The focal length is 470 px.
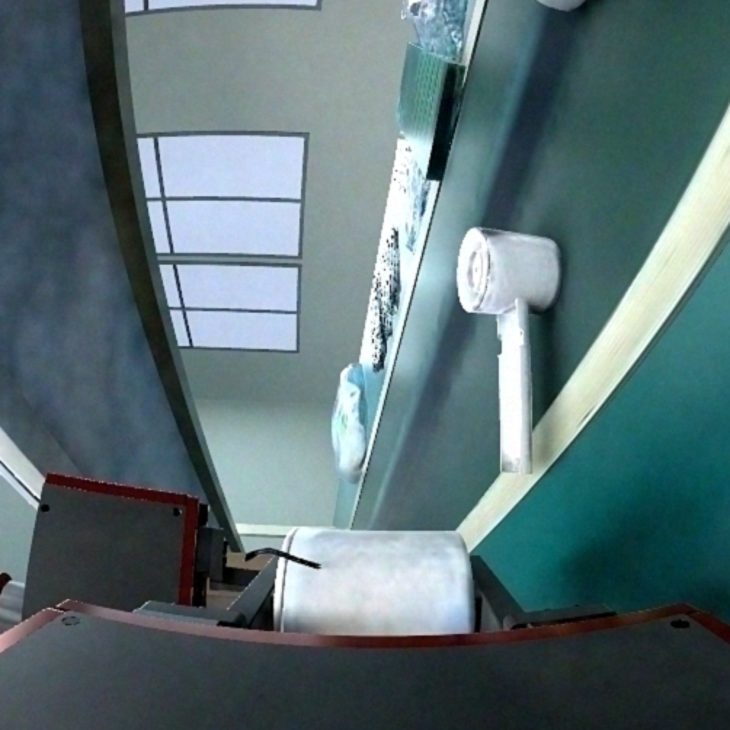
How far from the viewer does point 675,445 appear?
172 mm

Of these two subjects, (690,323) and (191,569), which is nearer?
(690,323)

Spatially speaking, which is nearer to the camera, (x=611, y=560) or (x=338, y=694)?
(x=338, y=694)

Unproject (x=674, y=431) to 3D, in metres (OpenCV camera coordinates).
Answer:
(0.135, 0.028, 0.174)

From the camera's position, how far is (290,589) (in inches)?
4.72

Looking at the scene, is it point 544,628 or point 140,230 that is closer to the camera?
point 544,628

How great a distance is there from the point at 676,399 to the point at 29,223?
51.1cm

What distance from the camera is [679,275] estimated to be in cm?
17.3

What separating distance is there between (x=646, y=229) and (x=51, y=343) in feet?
1.71

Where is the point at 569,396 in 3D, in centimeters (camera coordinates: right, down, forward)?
(12.4, 1.8, 26.8)

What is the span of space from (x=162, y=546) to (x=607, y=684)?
0.649ft

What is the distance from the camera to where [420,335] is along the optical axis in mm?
685

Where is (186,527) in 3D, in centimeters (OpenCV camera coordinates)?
(-8.6, 7.7, 20.7)

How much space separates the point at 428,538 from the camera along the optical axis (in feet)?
0.45

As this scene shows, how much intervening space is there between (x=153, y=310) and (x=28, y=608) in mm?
587

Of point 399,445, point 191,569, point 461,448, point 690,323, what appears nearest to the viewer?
point 690,323

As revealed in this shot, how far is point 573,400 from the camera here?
0.26 meters

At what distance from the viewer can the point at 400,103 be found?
0.79 m

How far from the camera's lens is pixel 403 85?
2.525ft

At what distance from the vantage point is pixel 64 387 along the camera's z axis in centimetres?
45.5

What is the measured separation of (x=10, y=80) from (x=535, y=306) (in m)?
0.46

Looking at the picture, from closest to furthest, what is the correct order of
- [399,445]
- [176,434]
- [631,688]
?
[631,688]
[399,445]
[176,434]

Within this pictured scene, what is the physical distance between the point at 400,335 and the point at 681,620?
29.85 inches
